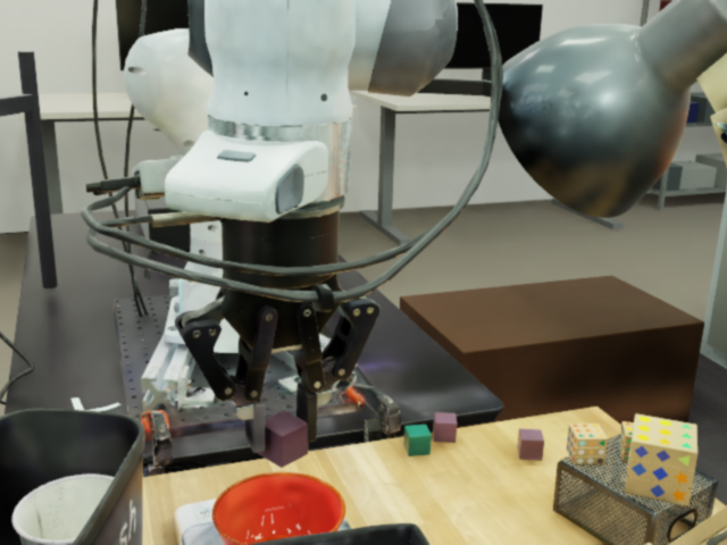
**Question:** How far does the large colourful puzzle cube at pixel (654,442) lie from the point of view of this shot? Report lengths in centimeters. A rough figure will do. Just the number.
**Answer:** 73

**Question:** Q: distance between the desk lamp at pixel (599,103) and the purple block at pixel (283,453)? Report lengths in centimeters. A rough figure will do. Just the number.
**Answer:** 32

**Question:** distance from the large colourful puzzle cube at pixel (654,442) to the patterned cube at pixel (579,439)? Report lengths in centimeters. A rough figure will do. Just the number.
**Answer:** 8

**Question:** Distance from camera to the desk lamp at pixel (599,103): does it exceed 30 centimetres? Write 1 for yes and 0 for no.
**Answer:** 1

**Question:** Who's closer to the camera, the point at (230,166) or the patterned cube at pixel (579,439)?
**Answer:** point at (230,166)

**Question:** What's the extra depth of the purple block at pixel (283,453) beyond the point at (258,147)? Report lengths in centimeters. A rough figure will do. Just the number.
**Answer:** 10

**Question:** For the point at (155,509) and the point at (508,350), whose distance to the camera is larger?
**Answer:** point at (508,350)

